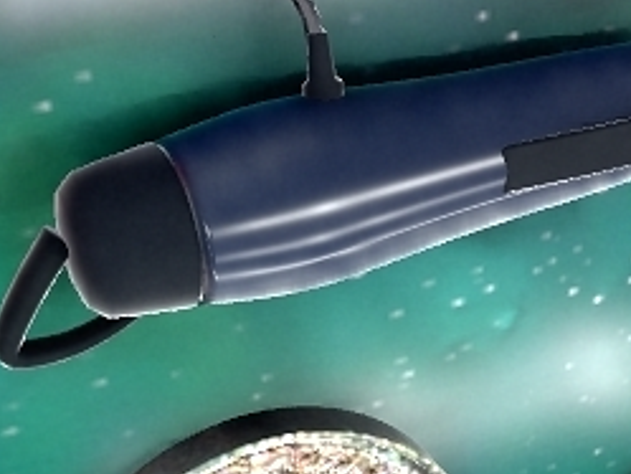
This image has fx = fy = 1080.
**For this image, determine the depth of the surface at [485, 216]. Answer in centimeters.**
Approx. 24.4 centimetres.

**Where along the depth axis is the surface at [396, 171], counting from the camera? Answer in centimeters.**
Approx. 22.7 centimetres.

**Could you estimate how far the surface at [117, 24] is from the camera? Answer in centimeters.**
Approx. 23.9 centimetres.

**How far away from the viewer does the surface at [102, 247] sit? Answer in centimeters.**
Approx. 21.2 centimetres.

